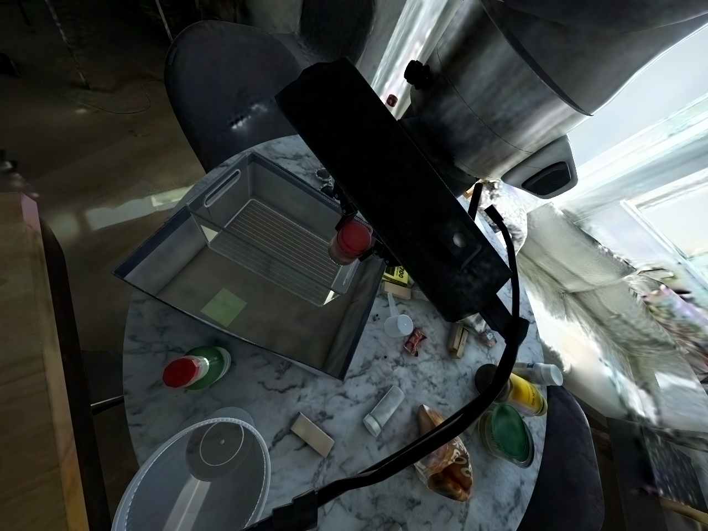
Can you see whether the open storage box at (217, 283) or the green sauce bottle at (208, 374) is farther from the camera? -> It's the open storage box.
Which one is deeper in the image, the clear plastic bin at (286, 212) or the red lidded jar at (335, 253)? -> The clear plastic bin is the more distant one.
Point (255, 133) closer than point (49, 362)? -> no
